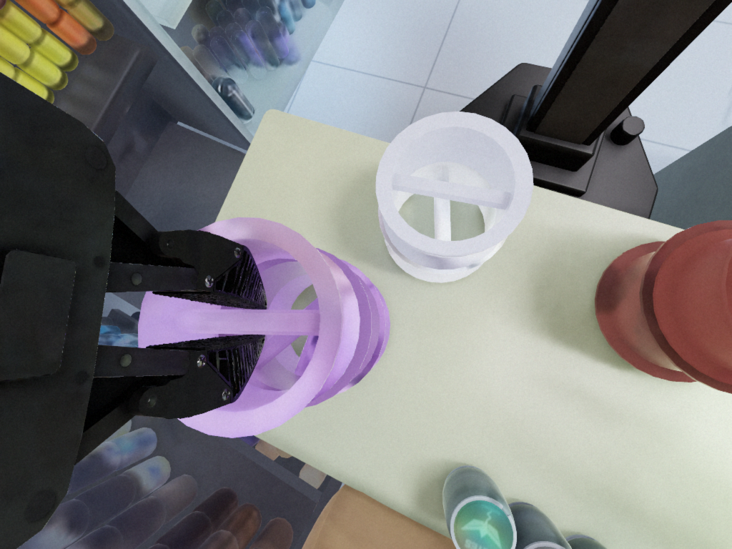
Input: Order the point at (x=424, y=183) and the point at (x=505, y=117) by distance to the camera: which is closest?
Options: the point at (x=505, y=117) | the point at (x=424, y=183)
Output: the point at (x=424, y=183)
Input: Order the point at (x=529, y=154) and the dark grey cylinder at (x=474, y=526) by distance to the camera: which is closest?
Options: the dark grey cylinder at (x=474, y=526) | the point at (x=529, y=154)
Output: the dark grey cylinder at (x=474, y=526)
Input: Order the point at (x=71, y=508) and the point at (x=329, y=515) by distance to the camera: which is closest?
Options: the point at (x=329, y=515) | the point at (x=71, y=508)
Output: the point at (x=329, y=515)
